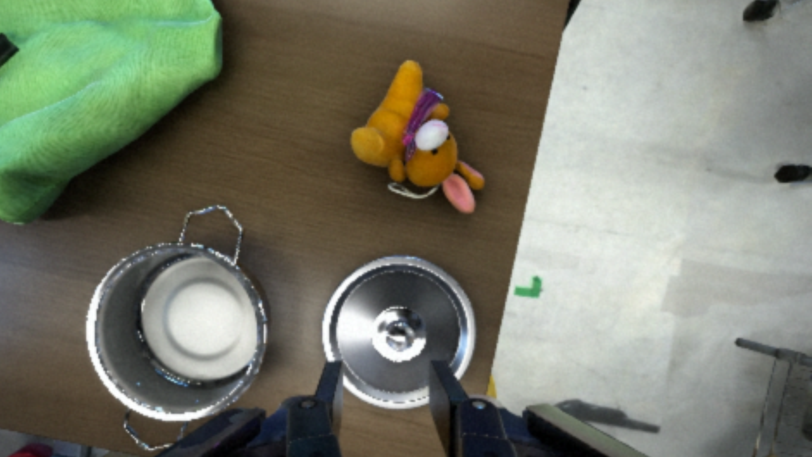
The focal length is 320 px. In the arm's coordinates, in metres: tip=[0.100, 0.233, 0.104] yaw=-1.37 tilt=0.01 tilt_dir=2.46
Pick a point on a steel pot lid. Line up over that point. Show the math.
Steel pot lid: at (388, 318)
Spot straight below the gripper: (382, 341)
Error right in the picture ≈ 0.004 m
Error up in the picture ≈ 0.014 m
Picture right, in the arm's axes = (cos(yaw), sin(yaw)) = (cos(-1.37), sin(-1.37)) = (0.199, -0.980)
Picture up, in the arm's axes = (-sin(yaw), cos(yaw)) = (0.980, 0.199)
Move = error right · picture right + error up · picture up = 0.004 · (0.199, -0.980) + 0.014 · (0.980, 0.199) = (0.015, -0.001) m
Target = tip + move = (0.100, 0.233) + (0.015, -0.001) = (0.115, 0.232) m
Distance to move = √(0.015² + (-0.001)²) = 0.015 m
Lined up before the move (within 0.02 m)? 0.015 < 0.02, so yes
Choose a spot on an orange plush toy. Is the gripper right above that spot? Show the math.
Orange plush toy: at (387, 128)
Spot straight below the gripper: (382, 341)
Error right in the picture ≈ 0.002 m
Error up in the picture ≈ 0.125 m
Picture right, in the arm's axes = (cos(yaw), sin(yaw)) = (cos(-1.37), sin(-1.37)) = (0.199, -0.980)
Picture up, in the arm's axes = (-sin(yaw), cos(yaw)) = (0.980, 0.199)
Move = error right · picture right + error up · picture up = 0.002 · (0.199, -0.980) + 0.125 · (0.980, 0.199) = (0.123, 0.023) m
Target = tip + move = (0.100, 0.233) + (0.123, 0.023) = (0.223, 0.256) m
Distance to move = √(0.123² + 0.023²) = 0.125 m
Lined up (within 0.02 m)? 0.125 ≥ 0.02, so no
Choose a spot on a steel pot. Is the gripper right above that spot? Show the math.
Steel pot: at (156, 331)
Spot straight below the gripper: (382, 341)
Error right in the picture ≈ -0.146 m
Error up in the picture ≈ 0.004 m
Picture right, in the arm's axes = (cos(yaw), sin(yaw)) = (cos(-1.37), sin(-1.37)) = (0.199, -0.980)
Picture up, in the arm's axes = (-sin(yaw), cos(yaw)) = (0.980, 0.199)
Move = error right · picture right + error up · picture up = -0.146 · (0.199, -0.980) + 0.004 · (0.980, 0.199) = (-0.025, 0.144) m
Target = tip + move = (0.100, 0.233) + (-0.025, 0.144) = (0.075, 0.377) m
Distance to move = √((-0.025)² + 0.144²) = 0.146 m
Lined up (within 0.02 m)? 0.146 ≥ 0.02, so no
